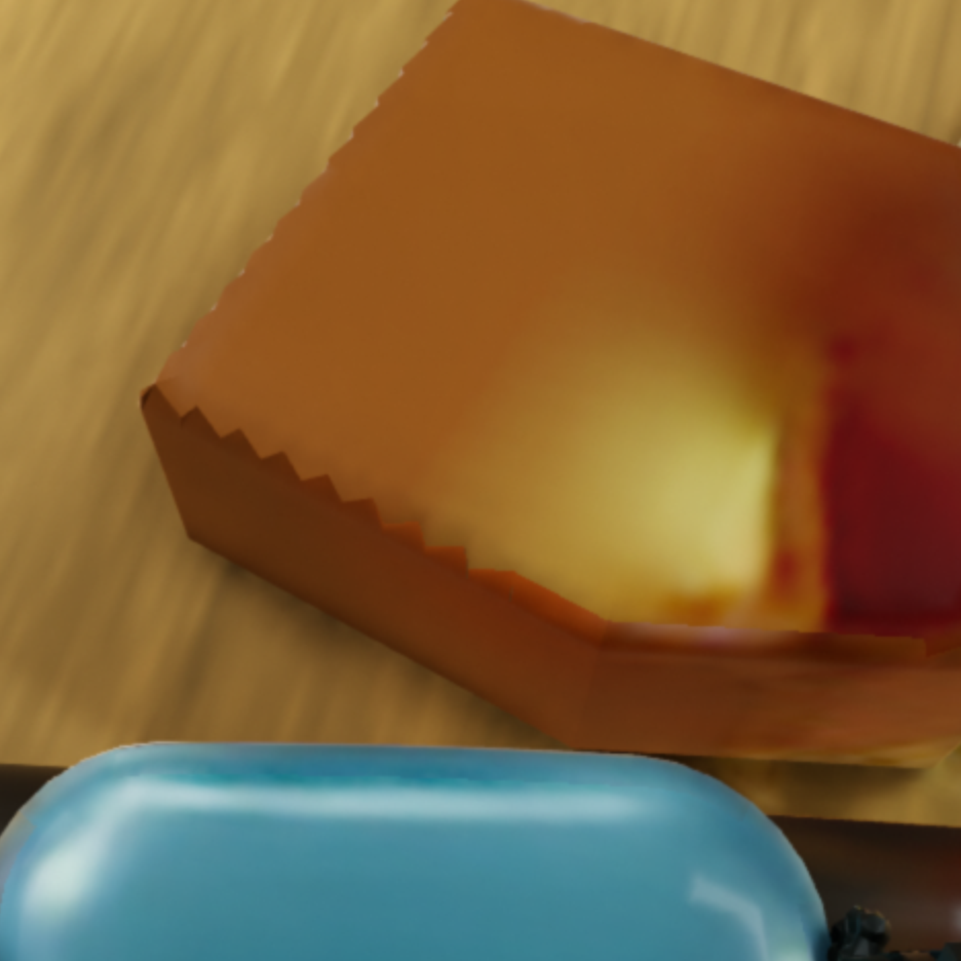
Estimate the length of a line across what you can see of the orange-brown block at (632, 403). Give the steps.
Real size ≈ 8.9 cm
Endpoints: (524, 722), (744, 74)
Size in pixels = √((744 − 524)² + (722 − 74)²) = 684 px
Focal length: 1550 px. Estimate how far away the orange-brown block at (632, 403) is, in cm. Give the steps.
Depth = focal length × real size ÷ size in pixels = 1550 × 8.9 ÷ 684 = 20.2 cm
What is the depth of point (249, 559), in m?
0.22
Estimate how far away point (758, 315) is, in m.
0.19
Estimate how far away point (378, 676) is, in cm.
21.5
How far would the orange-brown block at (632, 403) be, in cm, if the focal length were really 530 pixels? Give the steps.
Depth = focal length × real size ÷ size in pixels = 530 × 8.9 ÷ 684 = 6.9 cm
